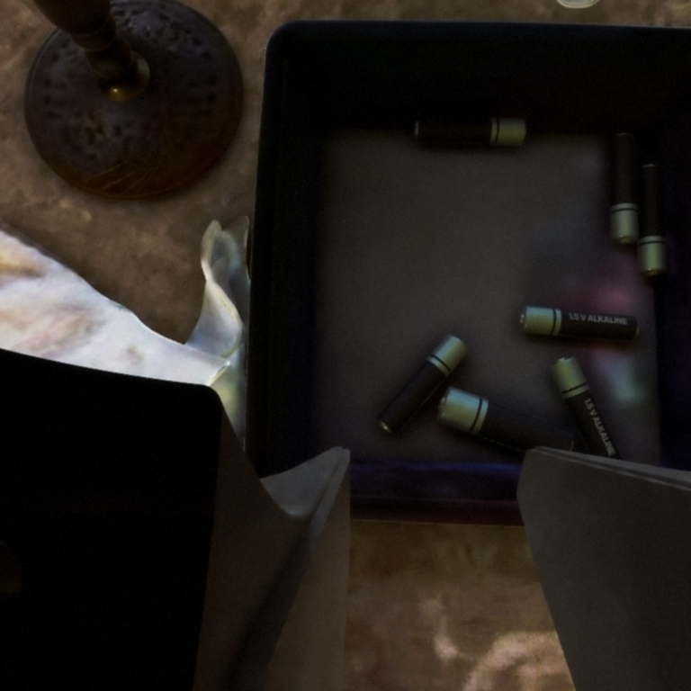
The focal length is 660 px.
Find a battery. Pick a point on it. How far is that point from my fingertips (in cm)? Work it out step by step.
Where the fingertips would meet: pixel (435, 469), depth ≈ 11.1 cm
Battery: pixel (478, 420), depth ≈ 24.1 cm
Forward = object depth - fingertip depth = 24.1 - 11.1 = 13.0 cm
Right of the fingertips ≈ 3.3 cm
Down from the fingertips ≈ 0.7 cm
Straight-line distance = √(forward² + right² + down²) = √(13.0² + 3.3² + 0.7²) = 13.4 cm
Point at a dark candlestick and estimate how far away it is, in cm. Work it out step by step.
Pixel: (84, 91)
Opposite edges: (23, 100), (243, 100)
Size in the image = 243 - 23 = 220 px
Physical size ≈ 9.3 cm
Depth = focal length · physical size / size in the image = 660 · 9.3 / 220 = 27.9 cm
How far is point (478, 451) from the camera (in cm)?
25.3
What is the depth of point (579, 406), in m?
0.25
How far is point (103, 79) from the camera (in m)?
0.26
